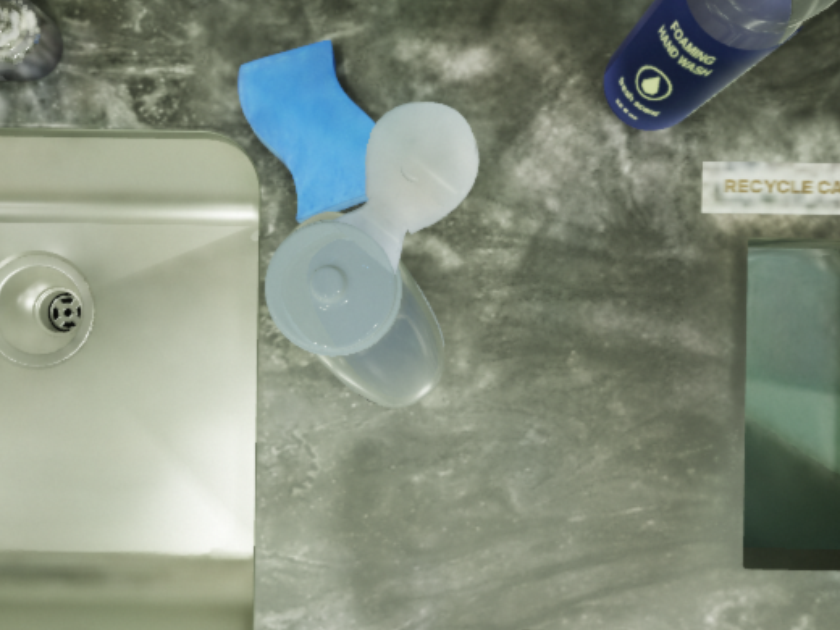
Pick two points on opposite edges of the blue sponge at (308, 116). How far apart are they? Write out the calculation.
True span ≈ 11.0 cm
Opposite edges: (277, 53), (352, 204)
Apparent span = √((352 - 277)² + (204 - 53)²) = 169 px
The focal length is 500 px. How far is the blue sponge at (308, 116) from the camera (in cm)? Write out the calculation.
Distance = focal length · true span / apparent span = 500 · 11.0 / 169 = 32.5 cm
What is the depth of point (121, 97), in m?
0.349
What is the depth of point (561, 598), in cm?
34.9
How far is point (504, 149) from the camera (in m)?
0.349
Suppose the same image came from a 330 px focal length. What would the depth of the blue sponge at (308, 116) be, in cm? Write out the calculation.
Distance = focal length · true span / apparent span = 330 · 11.0 / 169 = 21.5 cm
